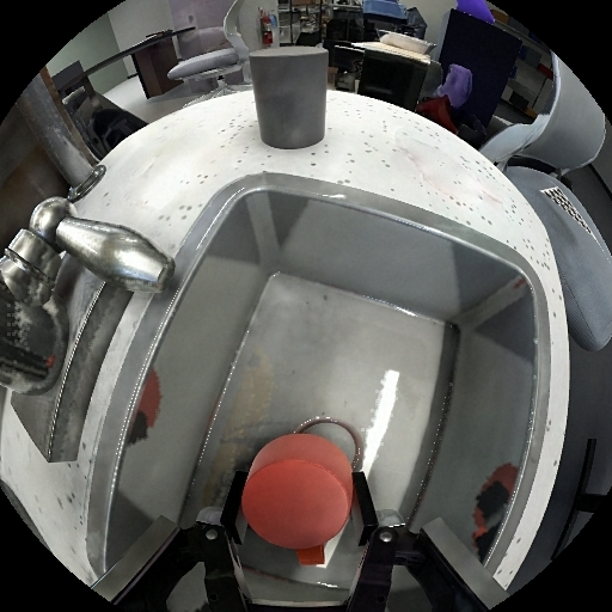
Estimate depth: the tap lever at x=106, y=244. Answer in inches.
2.3
Pick the nearer of the calibration chart at x=563, y=202 and the dark grey cylinder at x=286, y=87.
dark grey cylinder
Tell me the distance from the camera to the chair at x=233, y=57. Answer in inches.
31.4
If you stretched a string from the white bowl at x=383, y=41 straight to the calibration chart at x=563, y=202, how long would it be? Answer in inches.
29.7
Could you tell me how far apart the tap lever at x=106, y=244 and the spot at pixel x=269, y=538 really are? Answer in inches.
5.0
Tell me the distance between the dark grey cylinder at x=286, y=87 and the chair at x=233, y=57. Answer in inches.
58.4
Depth ordering question: the spot at pixel x=314, y=240 in front of the white bowl at x=383, y=41 relative to the camera?
yes
